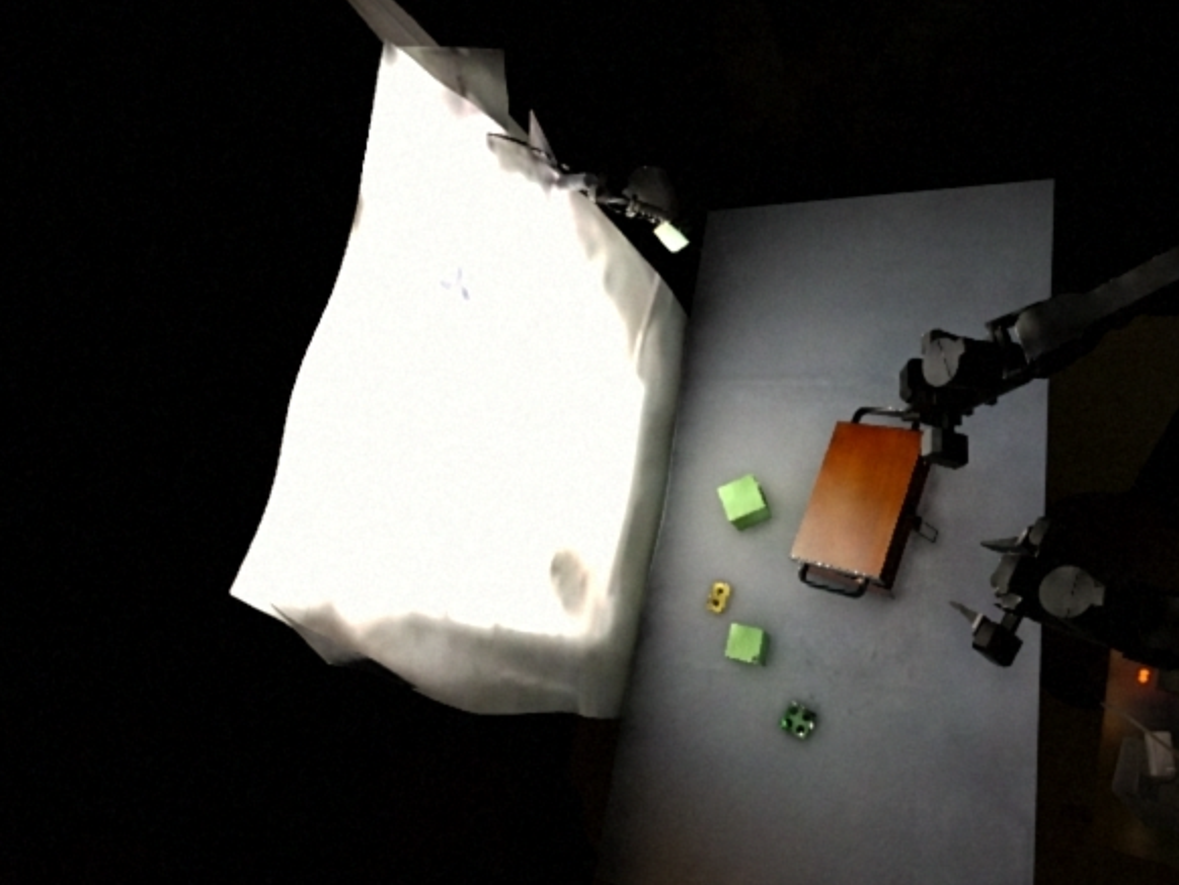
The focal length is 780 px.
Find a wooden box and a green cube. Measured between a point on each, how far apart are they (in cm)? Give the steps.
Wooden box: at (855, 523), depth ~ 109.7 cm
Green cube: at (742, 497), depth ~ 122.9 cm
Offset in the image plane ~ 15.0 cm
Depth offset = 122.9 - 109.7 = 13.2 cm
Total distance = sqrt(offset in the image plane**2 + depth offset**2) = sqrt(15.0**2 + 13.2**2) = 20.0 cm
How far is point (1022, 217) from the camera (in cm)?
128.0
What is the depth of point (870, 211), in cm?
138.3
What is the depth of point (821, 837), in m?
1.09
